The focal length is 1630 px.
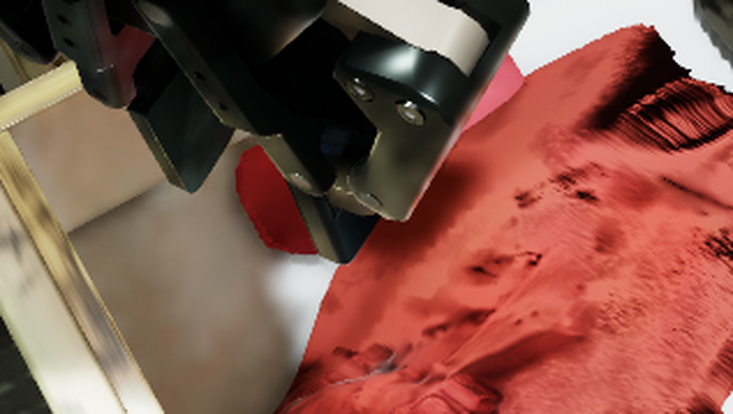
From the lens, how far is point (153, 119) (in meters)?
0.354

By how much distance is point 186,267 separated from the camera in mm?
697

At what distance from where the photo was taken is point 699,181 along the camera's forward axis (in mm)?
663

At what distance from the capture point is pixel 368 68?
26.9 cm

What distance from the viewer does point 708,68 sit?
746mm

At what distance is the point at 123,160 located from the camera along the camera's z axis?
0.653 metres

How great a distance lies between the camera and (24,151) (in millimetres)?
582

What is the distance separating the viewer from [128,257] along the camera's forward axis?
0.696 meters
